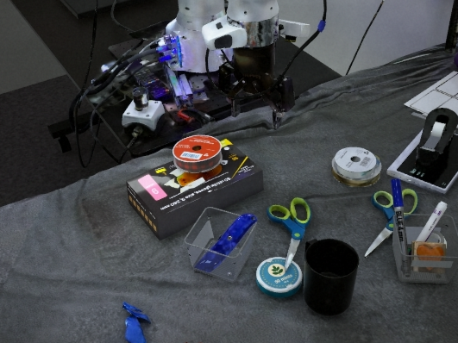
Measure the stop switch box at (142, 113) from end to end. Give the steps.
True span ≈ 9.3 cm
Endpoints: (127, 107), (163, 122)
Span in the image = sqrt((163 - 127)^2 + (122 - 107)^2) = 39 px
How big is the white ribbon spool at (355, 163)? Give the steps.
True span ≈ 9.4 cm
Endpoints: (334, 163), (379, 163)
Span in the image = 379 - 334 = 45 px
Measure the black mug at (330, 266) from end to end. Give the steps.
True span ≈ 12.4 cm
Endpoints: (329, 316), (332, 238)
Span in the image = sqrt((332 - 329)^2 + (316 - 238)^2) = 78 px
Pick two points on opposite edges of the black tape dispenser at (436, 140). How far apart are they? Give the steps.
True span ≈ 6.7 cm
Endpoints: (421, 135), (450, 146)
Span in the image = sqrt((450 - 421)^2 + (146 - 135)^2) = 31 px
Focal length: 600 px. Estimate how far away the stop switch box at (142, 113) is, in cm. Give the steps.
Depth = focal length * true span / span in the image = 600 * 9.3 / 39 = 143.1 cm
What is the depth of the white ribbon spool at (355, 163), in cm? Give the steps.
Depth = focal length * true span / span in the image = 600 * 9.4 / 45 = 125.3 cm
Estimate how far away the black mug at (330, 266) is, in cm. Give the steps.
Depth = focal length * true span / span in the image = 600 * 12.4 / 78 = 95.4 cm
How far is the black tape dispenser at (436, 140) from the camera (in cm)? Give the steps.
Depth = focal length * true span / span in the image = 600 * 6.7 / 31 = 129.7 cm
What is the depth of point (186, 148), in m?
1.223
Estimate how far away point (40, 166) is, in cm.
253.1
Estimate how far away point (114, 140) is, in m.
2.646
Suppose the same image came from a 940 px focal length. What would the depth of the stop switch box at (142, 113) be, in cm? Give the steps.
Depth = focal length * true span / span in the image = 940 * 9.3 / 39 = 224.2 cm
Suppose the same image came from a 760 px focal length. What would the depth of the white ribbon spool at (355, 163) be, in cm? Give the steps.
Depth = focal length * true span / span in the image = 760 * 9.4 / 45 = 158.8 cm
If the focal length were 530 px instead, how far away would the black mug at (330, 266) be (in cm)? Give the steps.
Depth = focal length * true span / span in the image = 530 * 12.4 / 78 = 84.3 cm
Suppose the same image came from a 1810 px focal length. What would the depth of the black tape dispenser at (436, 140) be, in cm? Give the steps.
Depth = focal length * true span / span in the image = 1810 * 6.7 / 31 = 391.2 cm
